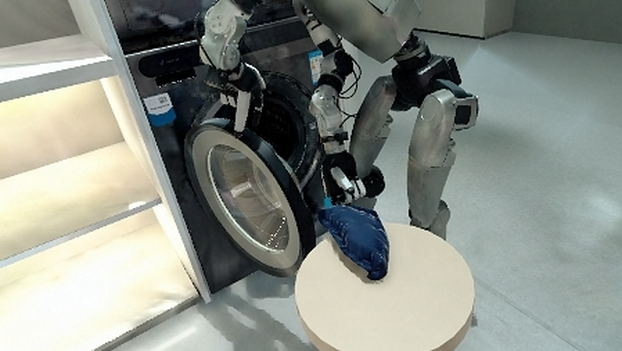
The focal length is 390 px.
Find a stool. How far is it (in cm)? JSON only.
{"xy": [425, 285], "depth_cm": 72.8}
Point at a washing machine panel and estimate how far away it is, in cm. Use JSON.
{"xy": [162, 78], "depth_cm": 104.7}
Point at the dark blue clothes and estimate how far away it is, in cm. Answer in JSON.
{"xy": [344, 226], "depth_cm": 82.3}
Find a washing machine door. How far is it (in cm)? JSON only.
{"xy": [230, 197], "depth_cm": 98.6}
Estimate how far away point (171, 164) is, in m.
1.117
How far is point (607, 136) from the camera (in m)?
2.058
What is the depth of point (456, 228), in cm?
154.9
